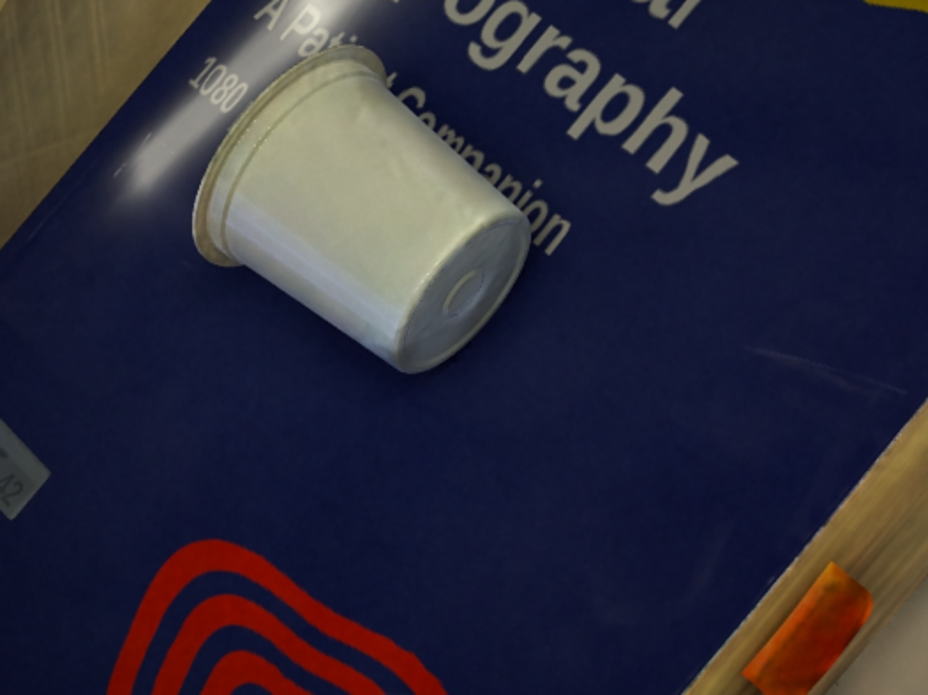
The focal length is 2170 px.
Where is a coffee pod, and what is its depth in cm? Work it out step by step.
Position in the image: (311, 210)
Edges: (245, 111), (472, 338)
Size in the image = √((472 - 245)² + (338 - 111)²) = 321 px
Real size ≈ 6.1 cm
Distance = focal length · real size / size in the image = 2170 · 6.1 / 321 = 41.2 cm
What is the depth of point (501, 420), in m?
0.405
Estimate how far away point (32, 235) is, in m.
0.463
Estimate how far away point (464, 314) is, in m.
0.402
